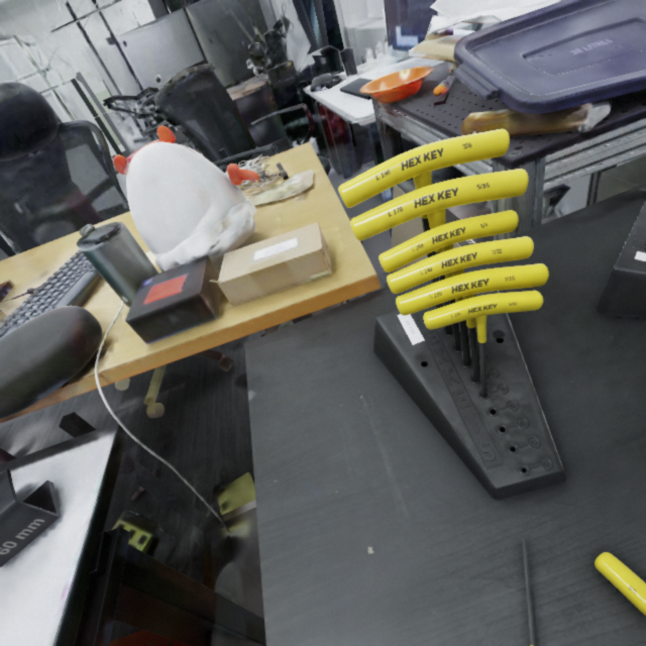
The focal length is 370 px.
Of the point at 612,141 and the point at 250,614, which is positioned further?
the point at 250,614

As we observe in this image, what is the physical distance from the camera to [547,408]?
32.5 centimetres

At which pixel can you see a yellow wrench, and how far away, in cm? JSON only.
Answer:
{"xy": [449, 287], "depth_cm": 26.4}

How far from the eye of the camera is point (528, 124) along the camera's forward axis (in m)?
0.521

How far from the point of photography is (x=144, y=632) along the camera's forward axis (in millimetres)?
985

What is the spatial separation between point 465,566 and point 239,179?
592 mm

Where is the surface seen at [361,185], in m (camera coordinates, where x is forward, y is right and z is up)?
(0.285, 0.030, 0.105)

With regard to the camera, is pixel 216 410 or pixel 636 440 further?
pixel 216 410

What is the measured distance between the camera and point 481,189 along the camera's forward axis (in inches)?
10.53

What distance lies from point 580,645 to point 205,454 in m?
1.306

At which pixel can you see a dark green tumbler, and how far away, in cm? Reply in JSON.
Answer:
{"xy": [113, 255], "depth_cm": 58.4}

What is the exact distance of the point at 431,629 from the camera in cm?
24.3

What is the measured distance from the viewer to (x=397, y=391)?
386mm

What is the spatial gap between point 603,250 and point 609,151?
7.16 inches

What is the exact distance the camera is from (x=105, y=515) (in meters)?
0.516

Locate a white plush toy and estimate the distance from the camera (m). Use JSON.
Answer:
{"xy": [172, 194], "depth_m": 0.545}

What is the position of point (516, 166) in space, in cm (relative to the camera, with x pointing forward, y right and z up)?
(50.8, 26.3, 21.4)

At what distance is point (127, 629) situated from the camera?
1.004 meters

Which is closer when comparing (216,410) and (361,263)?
(361,263)

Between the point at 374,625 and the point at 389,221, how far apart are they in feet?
0.931
